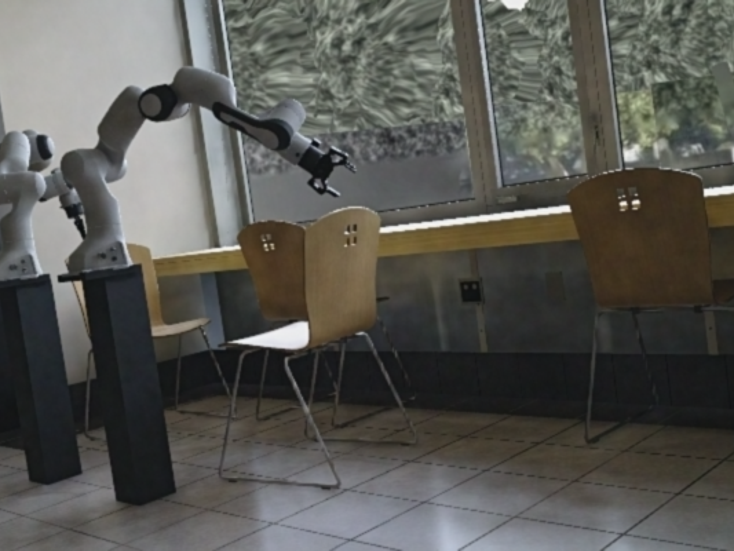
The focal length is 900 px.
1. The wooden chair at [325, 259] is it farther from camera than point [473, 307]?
no
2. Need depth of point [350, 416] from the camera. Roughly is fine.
3.7 meters
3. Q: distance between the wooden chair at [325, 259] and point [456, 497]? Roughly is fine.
0.8 meters
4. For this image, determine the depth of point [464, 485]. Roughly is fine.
2.6 meters
